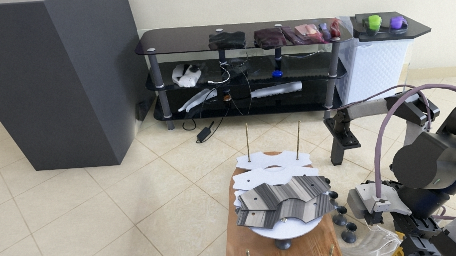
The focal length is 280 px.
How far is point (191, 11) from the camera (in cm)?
165.2
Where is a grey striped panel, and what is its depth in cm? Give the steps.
Pixel: (304, 192)
Edge pixels: (241, 203), (326, 182)
Size in the image = sqrt((326 - 241)^2 + (203 - 182)^2) = 88 px
Actual size ≈ 28.8 cm
Distance = focal length * actual size / size in the image = 280 * 28.8 / 88 = 91.6 cm
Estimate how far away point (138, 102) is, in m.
1.660
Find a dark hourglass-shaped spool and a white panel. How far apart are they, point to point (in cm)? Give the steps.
Dark hourglass-shaped spool: at (351, 228), depth ≈ 100.0 cm
White panel: at (274, 177), depth ≈ 95.3 cm
Offset in the image plane ≈ 33.7 cm
Depth offset = 100.0 - 95.3 = 4.7 cm
Total distance = sqrt(offset in the image plane^2 + depth offset^2) = sqrt(33.7^2 + 4.7^2) = 34.0 cm
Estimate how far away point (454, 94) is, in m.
1.776
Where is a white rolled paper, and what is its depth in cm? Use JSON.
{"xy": [286, 88], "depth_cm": 170.3}
